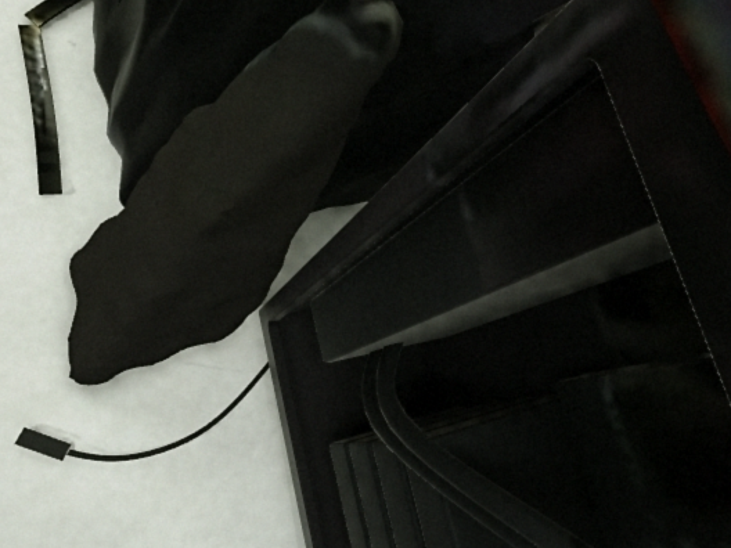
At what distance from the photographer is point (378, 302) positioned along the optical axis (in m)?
0.337

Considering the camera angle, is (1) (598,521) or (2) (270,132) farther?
(1) (598,521)

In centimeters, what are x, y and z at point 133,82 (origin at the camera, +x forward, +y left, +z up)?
(40.3, 17.1, 14.2)

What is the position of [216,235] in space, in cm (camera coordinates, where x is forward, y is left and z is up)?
(31.6, 8.5, 2.2)

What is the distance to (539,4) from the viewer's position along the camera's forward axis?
1.061 ft

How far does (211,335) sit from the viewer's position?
0.474m

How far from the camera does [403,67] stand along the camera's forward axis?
349 mm

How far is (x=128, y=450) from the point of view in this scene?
446 mm

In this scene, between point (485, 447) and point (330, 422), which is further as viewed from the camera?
point (330, 422)

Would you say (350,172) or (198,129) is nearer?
(198,129)

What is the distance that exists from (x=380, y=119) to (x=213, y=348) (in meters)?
0.245

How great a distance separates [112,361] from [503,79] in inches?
13.89

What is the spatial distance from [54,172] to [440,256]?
1.250 feet

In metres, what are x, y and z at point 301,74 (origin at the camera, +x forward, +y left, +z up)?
(0.238, 0.028, 0.087)

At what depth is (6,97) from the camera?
1.586 feet

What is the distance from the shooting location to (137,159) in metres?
0.408

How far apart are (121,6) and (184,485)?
0.394 meters

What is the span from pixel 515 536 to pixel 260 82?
0.773 feet

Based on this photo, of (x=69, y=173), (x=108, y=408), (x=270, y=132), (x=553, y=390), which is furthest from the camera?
(x=69, y=173)

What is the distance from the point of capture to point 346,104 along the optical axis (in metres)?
0.246

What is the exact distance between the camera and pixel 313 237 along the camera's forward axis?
1.853 feet

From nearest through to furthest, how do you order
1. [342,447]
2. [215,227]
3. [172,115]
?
[215,227]
[172,115]
[342,447]

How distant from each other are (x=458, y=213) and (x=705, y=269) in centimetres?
12.7
